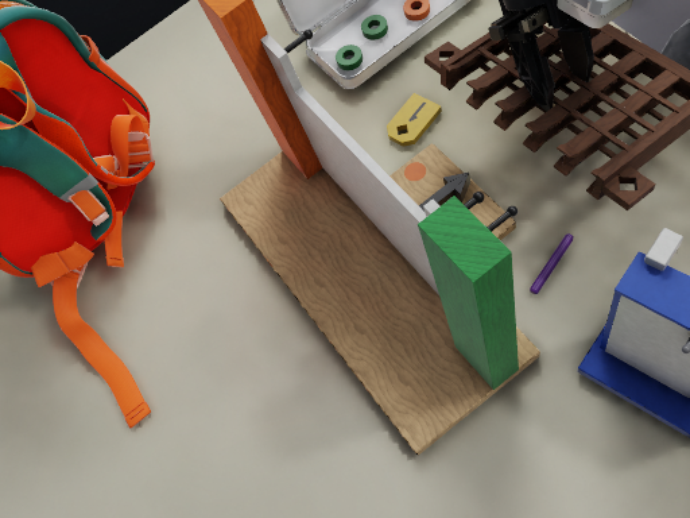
> Work out how far the brown lattice panel at (659, 88) is from the camera's viewpoint. (Unit: cm)
59.2 cm
> depth check: the dowel at (543, 271) vs the green ring at (371, 33), which is farther
The green ring
> Kindly provide the distance between the stand at (371, 265) and the brown lattice panel at (659, 88). (Unit: cm)
29.2 cm
> Which object has the greater depth, the spot at (681, 378) or the orange ring at (409, 8)?
The orange ring at (409, 8)
> Depth reading at the spot at (402, 443) in cm?
60.9 cm
